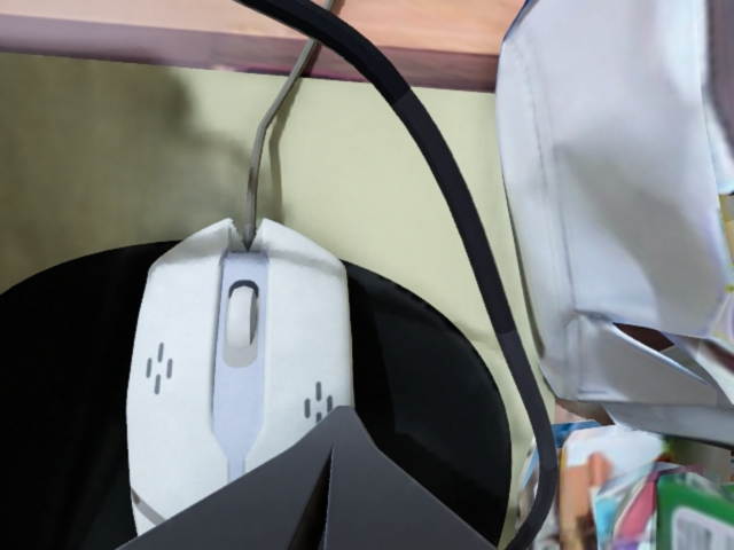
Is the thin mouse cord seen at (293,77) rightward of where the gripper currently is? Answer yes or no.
no

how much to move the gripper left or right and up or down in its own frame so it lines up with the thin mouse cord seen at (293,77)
18 mm to the left, 92 mm up

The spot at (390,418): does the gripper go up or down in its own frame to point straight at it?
down

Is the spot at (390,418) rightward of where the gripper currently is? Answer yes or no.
yes

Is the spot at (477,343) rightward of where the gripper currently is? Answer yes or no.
yes

